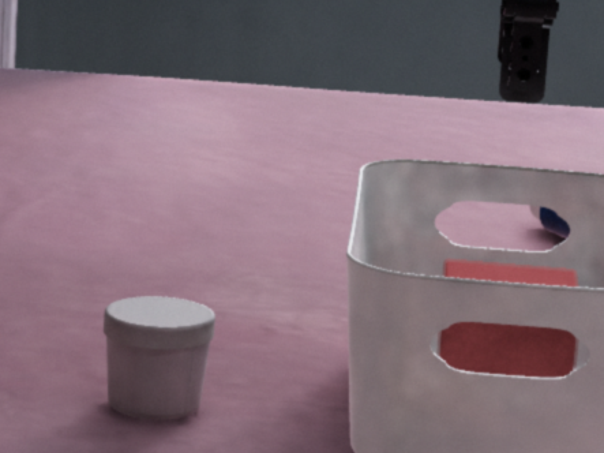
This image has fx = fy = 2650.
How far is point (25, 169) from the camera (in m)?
1.834
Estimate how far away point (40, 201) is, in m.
1.753
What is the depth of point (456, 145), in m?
2.005
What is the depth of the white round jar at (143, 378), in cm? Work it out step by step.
Actual size ≈ 4.8 cm
Opposite edges: (107, 377), (202, 382)
Size in pixels = sqrt((202 - 107)^2 + (382 - 377)^2) = 95 px
Distance = focal length * actual size / size in pixels = 2650 * 4.8 / 95 = 133.9 cm
